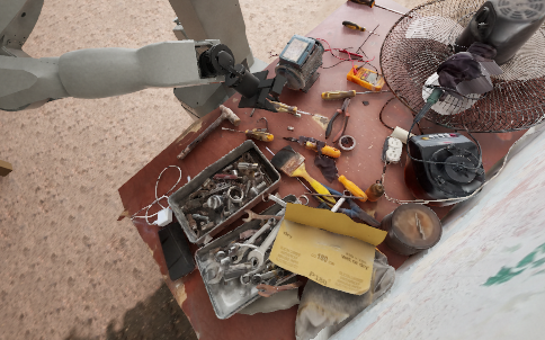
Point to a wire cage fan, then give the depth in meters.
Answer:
[519,15], 0.584 meters

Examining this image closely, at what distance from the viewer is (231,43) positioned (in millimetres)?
999

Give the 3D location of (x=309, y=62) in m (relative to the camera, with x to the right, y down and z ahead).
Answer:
(0.107, -0.319, 0.768)

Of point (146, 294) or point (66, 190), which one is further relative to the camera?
point (66, 190)

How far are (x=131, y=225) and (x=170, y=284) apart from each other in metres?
1.018

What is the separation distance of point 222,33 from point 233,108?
0.307 metres

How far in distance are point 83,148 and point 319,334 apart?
196.6 centimetres

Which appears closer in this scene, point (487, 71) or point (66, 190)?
point (487, 71)

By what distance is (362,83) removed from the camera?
82.7cm

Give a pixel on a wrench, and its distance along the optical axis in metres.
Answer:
[262, 248], 0.645 metres

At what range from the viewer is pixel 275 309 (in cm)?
63.0

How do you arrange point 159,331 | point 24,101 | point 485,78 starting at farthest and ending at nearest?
point 159,331, point 485,78, point 24,101

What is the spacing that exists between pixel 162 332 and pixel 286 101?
130.9 cm

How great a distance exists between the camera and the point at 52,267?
1555mm

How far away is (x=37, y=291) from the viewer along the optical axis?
1523 mm

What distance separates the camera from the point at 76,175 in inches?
68.29

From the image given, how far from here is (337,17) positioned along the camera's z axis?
94.2 cm

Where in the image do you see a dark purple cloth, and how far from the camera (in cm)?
(475, 74), 62.1 cm

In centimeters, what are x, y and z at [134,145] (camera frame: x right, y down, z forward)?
(-96.0, -16.9, 173.6)

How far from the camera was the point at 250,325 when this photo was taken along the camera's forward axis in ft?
2.216
